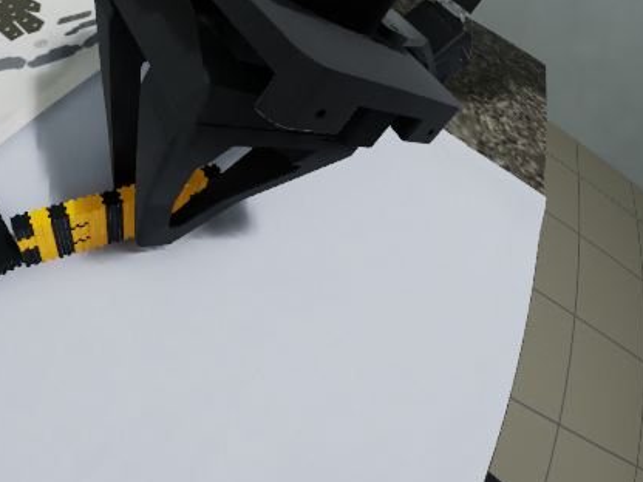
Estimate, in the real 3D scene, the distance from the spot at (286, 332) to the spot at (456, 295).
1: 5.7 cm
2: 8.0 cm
2

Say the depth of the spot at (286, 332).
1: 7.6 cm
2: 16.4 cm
2

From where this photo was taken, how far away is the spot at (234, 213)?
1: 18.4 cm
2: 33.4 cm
1

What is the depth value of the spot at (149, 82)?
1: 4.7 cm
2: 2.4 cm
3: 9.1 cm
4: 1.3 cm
3

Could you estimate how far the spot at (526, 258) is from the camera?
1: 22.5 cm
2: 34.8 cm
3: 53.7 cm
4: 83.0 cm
1

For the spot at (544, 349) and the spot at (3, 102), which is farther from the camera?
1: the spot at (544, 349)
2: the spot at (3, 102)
1

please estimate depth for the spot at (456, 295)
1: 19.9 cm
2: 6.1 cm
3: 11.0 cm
1

